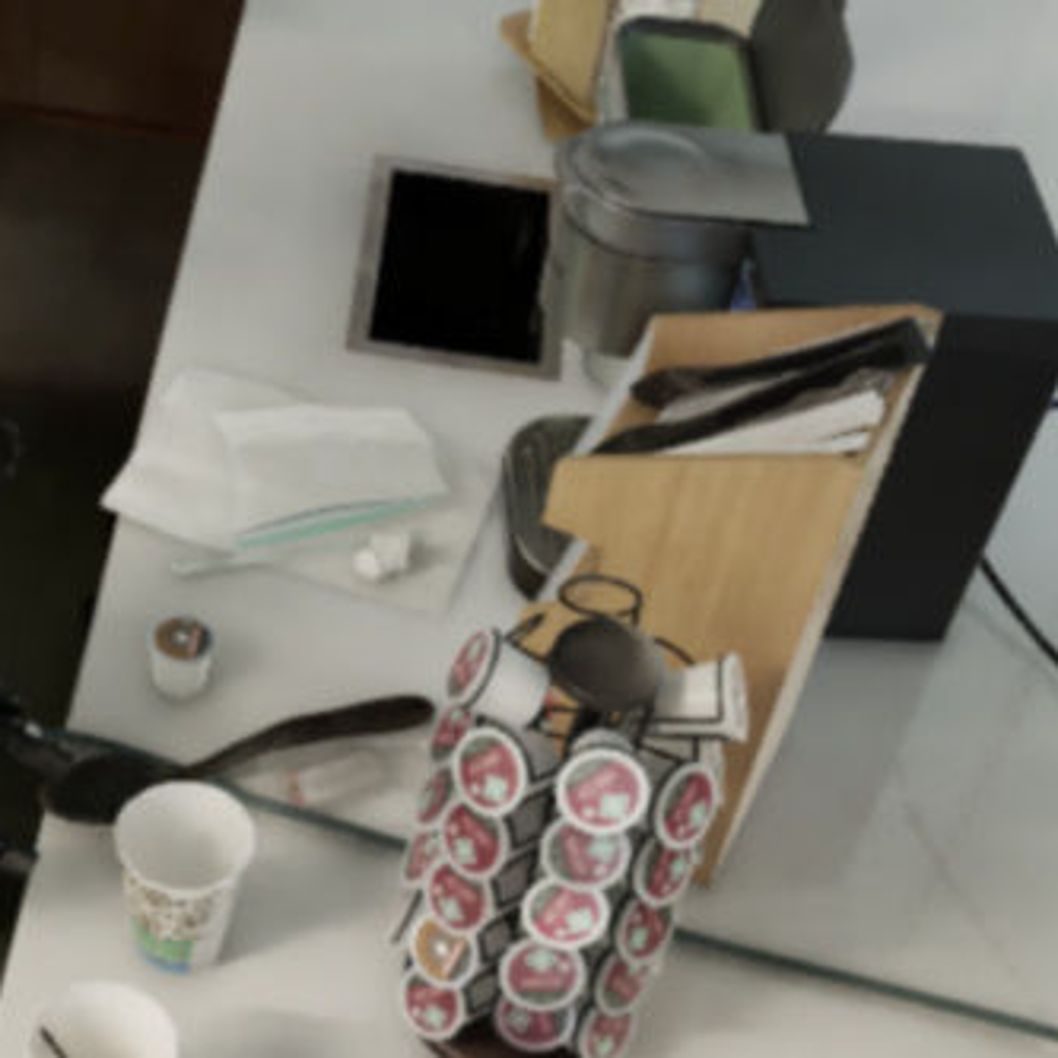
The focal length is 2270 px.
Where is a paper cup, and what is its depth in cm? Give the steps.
Location: (169, 868)
Opposite edges: (185, 781), (185, 975)
Size in the image = 975 − 781 = 194 px
True size ≈ 13.1 cm
Depth = focal length × true size / size in the image = 2270 × 13.1 / 194 = 153.3 cm
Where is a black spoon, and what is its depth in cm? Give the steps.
Location: (87, 795)
Opposite edges: (47, 811), (393, 695)
Size in the image = √((393 − 47)² + (811 − 695)²) = 365 px
True size ≈ 26.7 cm
Depth = focal length × true size / size in the image = 2270 × 26.7 / 365 = 166.1 cm
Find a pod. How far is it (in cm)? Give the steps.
Location: (484, 779)
Opposite edges: (457, 744), (522, 800)
Size in the image = √((522 − 457)² + (800 − 744)²) = 86 px
True size ≈ 5.0 cm
Depth = focal length × true size / size in the image = 2270 × 5.0 / 86 = 132.0 cm
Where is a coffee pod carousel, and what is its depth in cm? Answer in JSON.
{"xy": [595, 681], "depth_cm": 124.5}
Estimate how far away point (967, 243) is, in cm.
158.4
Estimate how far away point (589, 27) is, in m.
2.11
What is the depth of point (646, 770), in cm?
126.2
